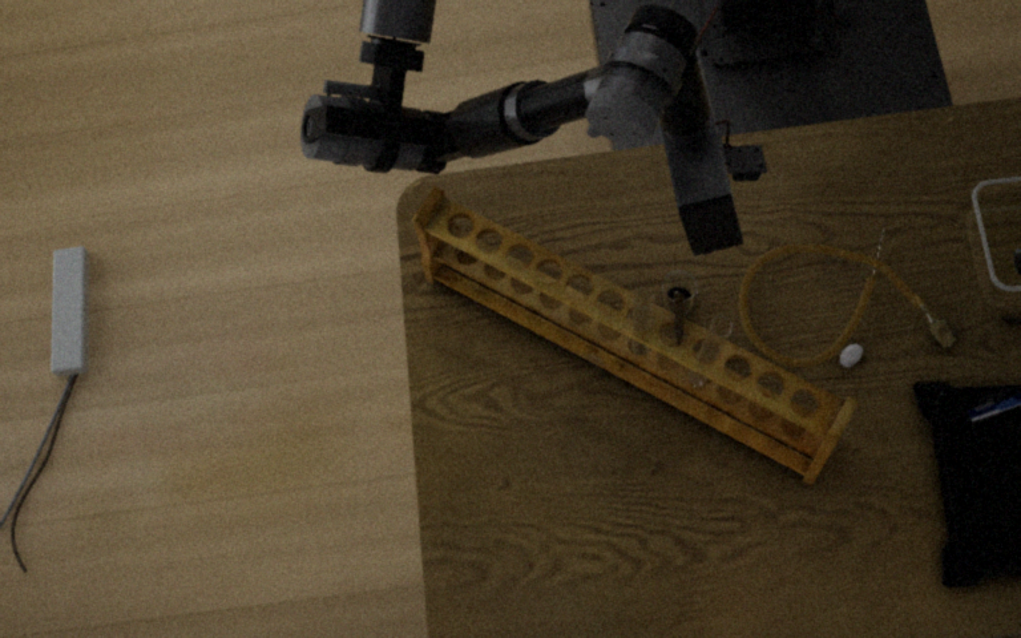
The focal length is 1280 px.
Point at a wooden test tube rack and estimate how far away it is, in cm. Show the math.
Pixel: (789, 427)
Endpoints: (416, 231), (835, 443)
Span in the image = √((835 − 416)² + (443 − 231)²) = 470 px
Physical span ≈ 49.0 cm
Distance from the camera = focal length × physical span ÷ span in the image = 1280 × 49.0 ÷ 470 = 133.4 cm
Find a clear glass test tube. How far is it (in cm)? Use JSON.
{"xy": [718, 335], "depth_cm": 121.3}
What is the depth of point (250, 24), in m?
2.51
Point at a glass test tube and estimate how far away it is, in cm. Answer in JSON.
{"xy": [641, 305], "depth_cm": 126.6}
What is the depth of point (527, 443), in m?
1.40
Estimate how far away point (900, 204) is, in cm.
145.5
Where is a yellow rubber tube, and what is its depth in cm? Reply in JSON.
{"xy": [856, 317], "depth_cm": 140.1}
